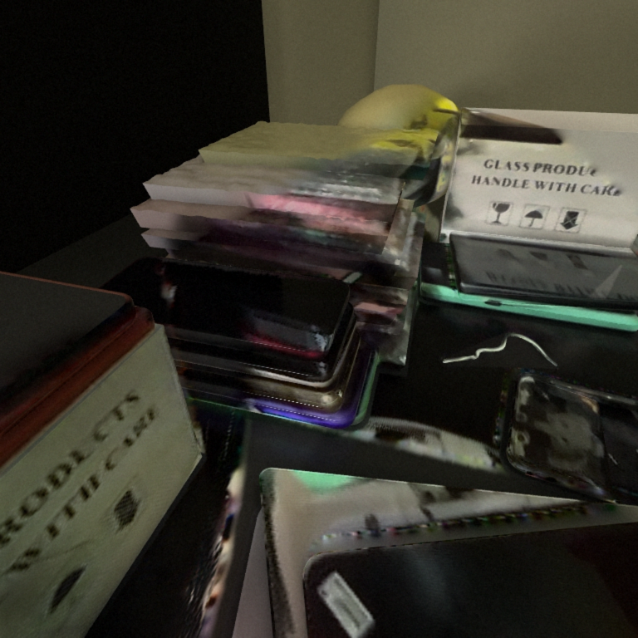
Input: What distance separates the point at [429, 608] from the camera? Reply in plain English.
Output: That's 5.5 inches.
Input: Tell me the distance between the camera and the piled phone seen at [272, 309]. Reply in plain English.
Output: Roughly 9.1 inches from the viewpoint.
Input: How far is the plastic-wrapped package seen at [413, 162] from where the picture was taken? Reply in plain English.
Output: Looks like 12.2 inches.
